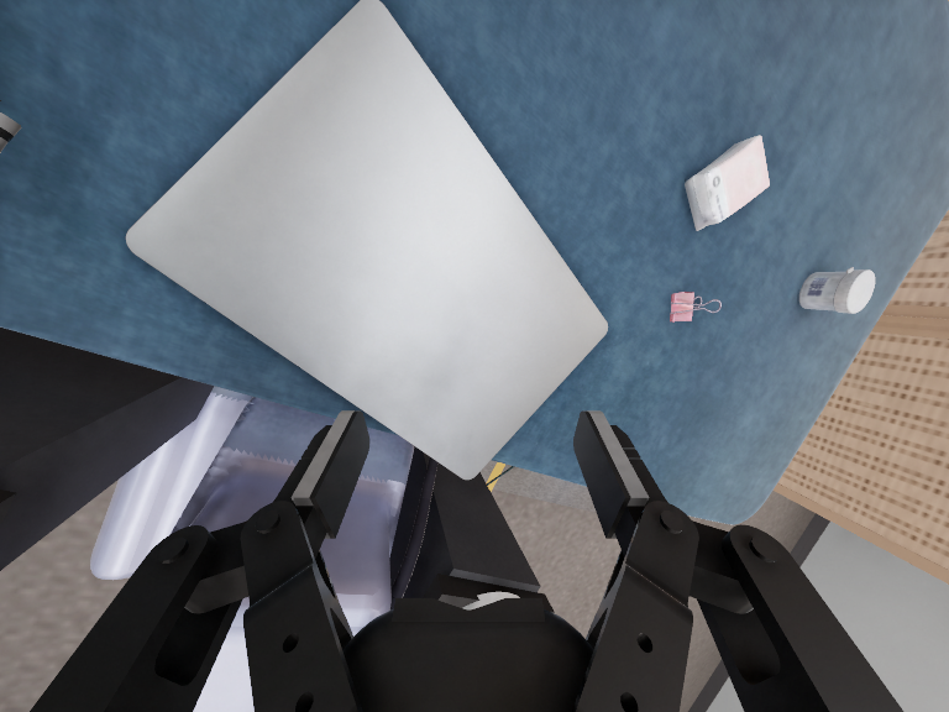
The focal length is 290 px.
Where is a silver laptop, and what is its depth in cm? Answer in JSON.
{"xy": [323, 244], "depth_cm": 19.5}
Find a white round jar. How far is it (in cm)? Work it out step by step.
Location: (822, 296)
Edges: (821, 310), (823, 271)
Size in pixels = √((823 − 821)² + (310 − 271)²) = 39 px
True size ≈ 5.0 cm
Distance from the camera = focal length × true size ÷ size in pixels = 290 × 5.0 ÷ 39 = 37.2 cm
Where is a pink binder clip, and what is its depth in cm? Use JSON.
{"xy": [681, 308], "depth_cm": 32.2}
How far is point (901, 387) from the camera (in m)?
0.656
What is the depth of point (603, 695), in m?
0.045
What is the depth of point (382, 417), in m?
0.240
